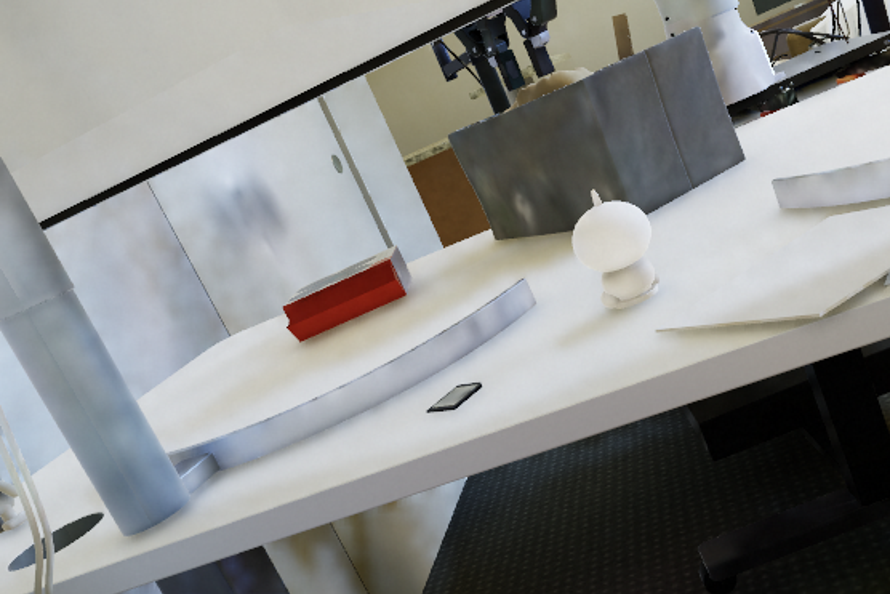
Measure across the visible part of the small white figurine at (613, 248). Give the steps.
Actual span ≈ 6.5 cm
Endpoints: (606, 201), (623, 307)
Apparent span = √((623 − 606)² + (307 − 201)²) = 107 px
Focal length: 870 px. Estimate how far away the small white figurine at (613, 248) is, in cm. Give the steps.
Depth = focal length × actual span ÷ apparent span = 870 × 6.5 ÷ 107 = 52.9 cm
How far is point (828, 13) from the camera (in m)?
2.312
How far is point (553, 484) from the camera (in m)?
2.282
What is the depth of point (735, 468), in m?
1.963
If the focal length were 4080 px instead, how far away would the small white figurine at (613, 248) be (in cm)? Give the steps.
Depth = focal length × actual span ÷ apparent span = 4080 × 6.5 ÷ 107 = 247.9 cm
